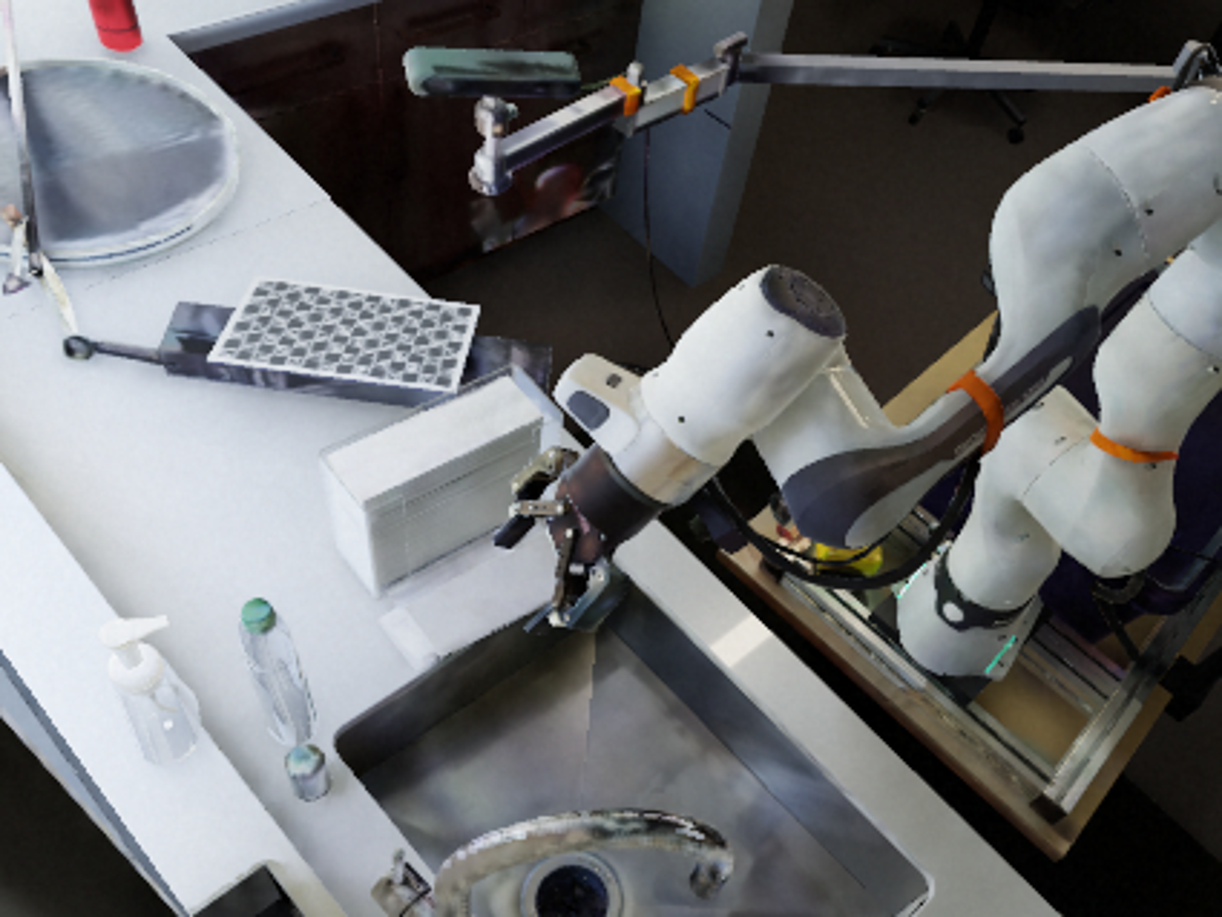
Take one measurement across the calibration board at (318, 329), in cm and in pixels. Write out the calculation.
Actual span ≈ 29.9 cm
Endpoints: (230, 318), (468, 350)
Apparent span = √((468 - 230)² + (350 - 318)²) = 240 px
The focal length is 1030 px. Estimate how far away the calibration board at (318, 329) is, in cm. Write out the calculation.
Depth = focal length · actual span / apparent span = 1030 · 29.9 / 240 = 128.3 cm
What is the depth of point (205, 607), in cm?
117.1
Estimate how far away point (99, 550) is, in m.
1.185
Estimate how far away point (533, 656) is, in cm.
138.7
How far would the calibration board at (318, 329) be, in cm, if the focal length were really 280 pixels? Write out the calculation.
Depth = focal length · actual span / apparent span = 280 · 29.9 / 240 = 34.9 cm
